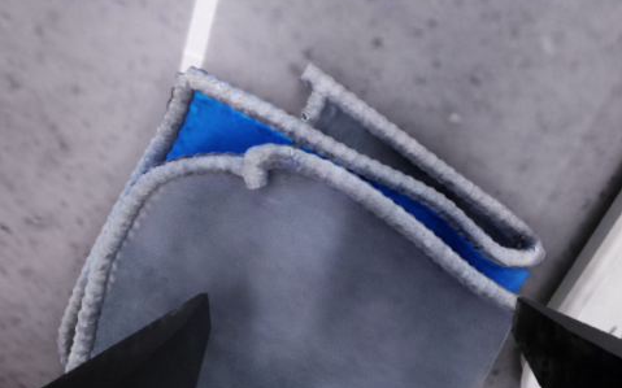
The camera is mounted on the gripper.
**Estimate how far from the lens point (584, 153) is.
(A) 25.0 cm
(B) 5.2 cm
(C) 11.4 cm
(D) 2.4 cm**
C

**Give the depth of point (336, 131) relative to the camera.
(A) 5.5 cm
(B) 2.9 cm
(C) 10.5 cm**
C

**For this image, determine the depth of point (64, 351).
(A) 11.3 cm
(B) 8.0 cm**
A

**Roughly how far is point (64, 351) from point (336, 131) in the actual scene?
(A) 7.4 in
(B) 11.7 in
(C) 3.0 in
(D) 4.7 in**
D

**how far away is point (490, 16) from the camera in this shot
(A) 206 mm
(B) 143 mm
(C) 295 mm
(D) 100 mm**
D

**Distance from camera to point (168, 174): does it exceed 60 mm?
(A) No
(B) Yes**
B

